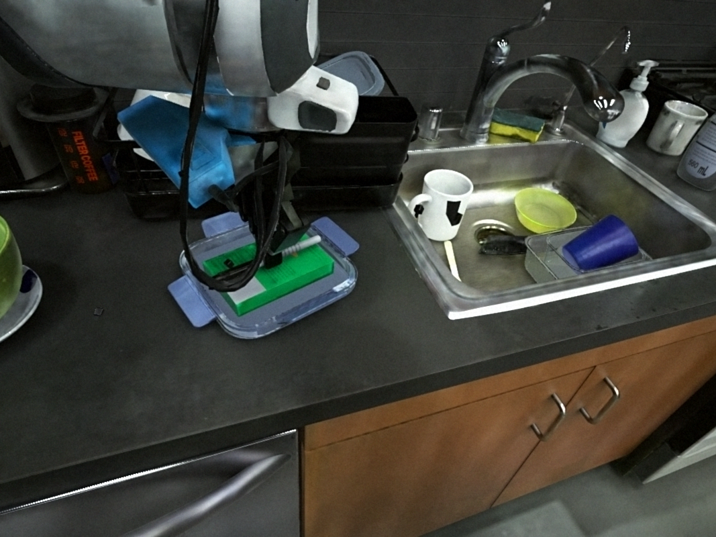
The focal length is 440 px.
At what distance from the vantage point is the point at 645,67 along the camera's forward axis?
82.2 centimetres

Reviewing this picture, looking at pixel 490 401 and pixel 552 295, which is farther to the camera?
pixel 490 401

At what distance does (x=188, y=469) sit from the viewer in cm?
42.3

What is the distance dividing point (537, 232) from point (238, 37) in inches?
30.06

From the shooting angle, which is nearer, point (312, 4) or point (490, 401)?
point (312, 4)

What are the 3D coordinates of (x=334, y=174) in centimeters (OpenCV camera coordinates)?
(-3.1, -12.7, 60.3)

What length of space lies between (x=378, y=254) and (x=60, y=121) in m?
0.41

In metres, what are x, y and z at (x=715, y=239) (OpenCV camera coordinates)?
(0.575, -0.047, 0.688)

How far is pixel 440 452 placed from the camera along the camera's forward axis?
27.32 inches

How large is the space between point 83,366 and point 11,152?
332 mm

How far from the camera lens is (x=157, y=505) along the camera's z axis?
44.9cm

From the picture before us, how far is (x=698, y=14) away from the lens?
1010 millimetres

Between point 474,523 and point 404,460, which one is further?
point 474,523

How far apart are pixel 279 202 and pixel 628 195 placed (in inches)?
30.50

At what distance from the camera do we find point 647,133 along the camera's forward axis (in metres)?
0.99

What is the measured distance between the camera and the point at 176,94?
56.2 cm

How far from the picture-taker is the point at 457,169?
88.2 centimetres
